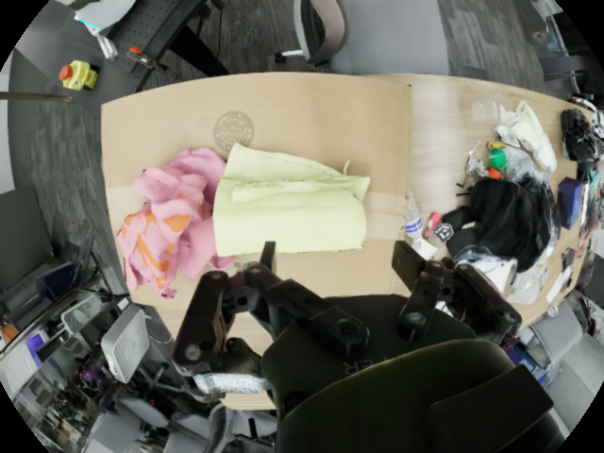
So how far away from us is the yellow-green cloth located at <293, 204> in this picture? Answer in centimetres. about 23.1 centimeters
Quick one: depth of point <434, 242>? Answer in centimetres. about 61.3 centimeters
Estimate the extra distance from the camera to the foil wrapper located at <472, 160> compared with point <498, 314>. Answer in centimetres. about 45.3 centimeters
How far from the camera would you say the stop button located at <84, 81> is? Answer in centimetres. about 31.2 centimeters
Which is nearer to the camera, would you say: the pink shirt located at <179, 209> or the blue box located at <564, 212>? the pink shirt
Is the separation between point <553, 161> and the camera under 30 centimeters? no
Is the distance from the camera to the black shirt located at <506, 229> greater than the distance to the chair located at <543, 325>? no
Looking at this photo, what's the depth of point <345, 335>? Answer in centimetres. about 6.3 centimeters
